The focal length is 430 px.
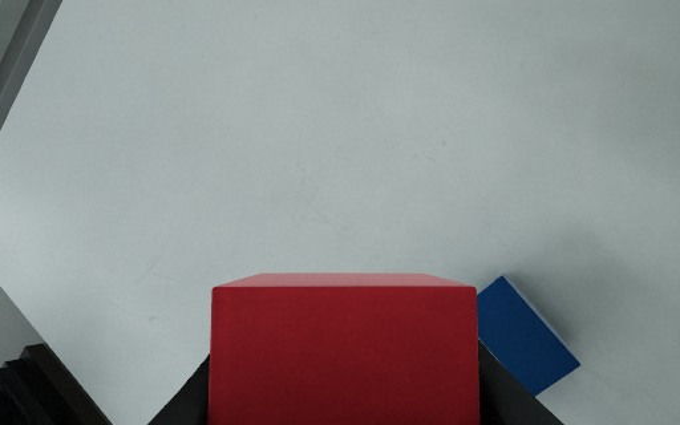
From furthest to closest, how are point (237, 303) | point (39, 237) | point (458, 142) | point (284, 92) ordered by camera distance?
point (39, 237) > point (284, 92) > point (458, 142) > point (237, 303)

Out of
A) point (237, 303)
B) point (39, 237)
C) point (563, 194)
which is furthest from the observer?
point (39, 237)

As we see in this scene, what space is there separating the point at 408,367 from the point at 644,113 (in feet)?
0.760

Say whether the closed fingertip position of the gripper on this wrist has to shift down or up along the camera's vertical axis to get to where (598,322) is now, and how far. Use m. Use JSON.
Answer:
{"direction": "down", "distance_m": 0.020}

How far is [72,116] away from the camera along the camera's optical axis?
16.14 inches

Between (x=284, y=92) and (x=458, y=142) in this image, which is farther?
(x=284, y=92)

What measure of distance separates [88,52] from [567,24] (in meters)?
0.410

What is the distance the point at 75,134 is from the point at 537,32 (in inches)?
15.78

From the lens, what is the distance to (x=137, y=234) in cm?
36.3

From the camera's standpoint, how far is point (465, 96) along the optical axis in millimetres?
269

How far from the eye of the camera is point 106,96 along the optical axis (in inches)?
15.52

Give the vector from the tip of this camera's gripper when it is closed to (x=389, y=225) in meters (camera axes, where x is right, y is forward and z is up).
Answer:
(0.032, 0.169, 0.031)

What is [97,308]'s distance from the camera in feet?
1.221

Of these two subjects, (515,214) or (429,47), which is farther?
(429,47)

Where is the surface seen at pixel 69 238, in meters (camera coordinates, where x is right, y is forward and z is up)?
(-0.250, 0.394, -0.024)

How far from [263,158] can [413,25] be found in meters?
0.141

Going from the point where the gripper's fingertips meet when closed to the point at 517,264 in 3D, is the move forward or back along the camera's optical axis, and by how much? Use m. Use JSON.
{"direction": "forward", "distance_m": 0.137}

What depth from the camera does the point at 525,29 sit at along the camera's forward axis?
0.851 feet

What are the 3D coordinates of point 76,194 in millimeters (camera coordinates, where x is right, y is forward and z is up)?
(-245, 397, 17)

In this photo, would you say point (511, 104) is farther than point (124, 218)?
No

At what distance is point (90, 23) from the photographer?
0.413 metres

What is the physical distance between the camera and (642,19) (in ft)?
0.776

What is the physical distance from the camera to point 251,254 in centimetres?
31.8

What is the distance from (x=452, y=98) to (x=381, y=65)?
55 millimetres

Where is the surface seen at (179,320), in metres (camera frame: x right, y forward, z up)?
(-0.126, 0.337, -0.085)

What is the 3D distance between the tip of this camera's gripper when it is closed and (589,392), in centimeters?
18.6

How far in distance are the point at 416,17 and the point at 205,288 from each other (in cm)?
25.0
